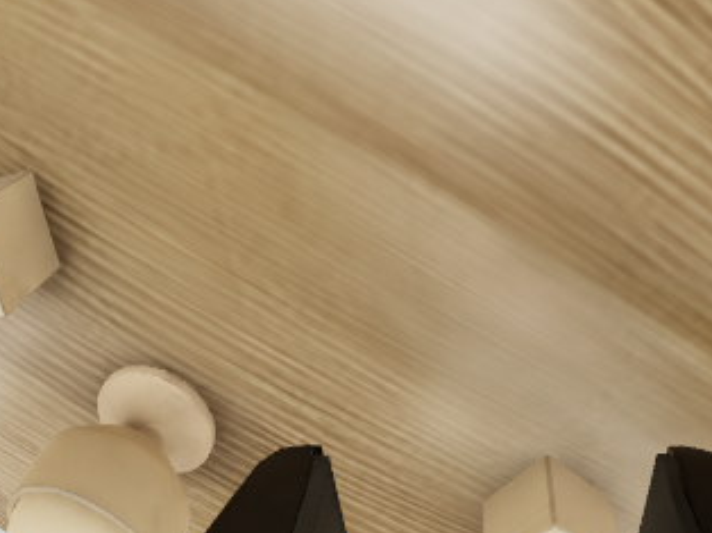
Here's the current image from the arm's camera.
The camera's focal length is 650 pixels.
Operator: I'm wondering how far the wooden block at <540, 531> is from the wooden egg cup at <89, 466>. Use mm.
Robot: 119 millimetres.
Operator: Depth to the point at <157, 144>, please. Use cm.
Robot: 16.0 centimetres.
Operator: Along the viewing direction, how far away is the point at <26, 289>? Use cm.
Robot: 16.4 centimetres.
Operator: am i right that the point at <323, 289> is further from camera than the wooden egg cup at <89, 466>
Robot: Yes.
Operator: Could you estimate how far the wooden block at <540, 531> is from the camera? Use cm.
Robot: 15.8 centimetres.
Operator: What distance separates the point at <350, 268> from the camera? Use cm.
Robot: 16.6 centimetres.
